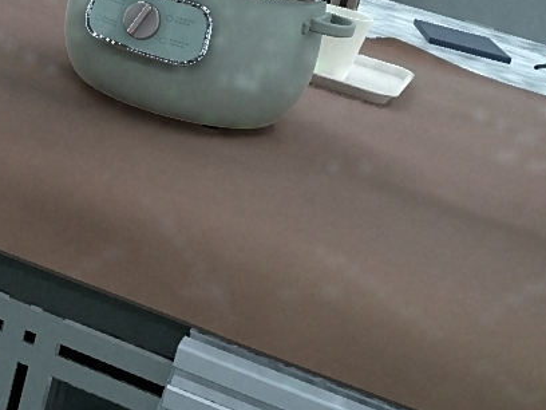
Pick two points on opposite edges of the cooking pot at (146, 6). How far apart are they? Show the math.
Physical size ≈ 24.4 cm
Edge pixels: (68, 0), (314, 67)
Size in the image = √((314 - 68)² + (67 - 0)²) = 255 px
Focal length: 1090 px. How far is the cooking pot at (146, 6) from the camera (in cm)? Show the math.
Depth = focal length × physical size / size in the image = 1090 × 24.4 / 255 = 104.3 cm
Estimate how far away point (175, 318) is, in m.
0.624
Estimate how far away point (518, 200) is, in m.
1.049
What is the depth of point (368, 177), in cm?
100.0
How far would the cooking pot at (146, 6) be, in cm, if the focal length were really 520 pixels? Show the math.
Depth = focal length × physical size / size in the image = 520 × 24.4 / 255 = 49.8 cm
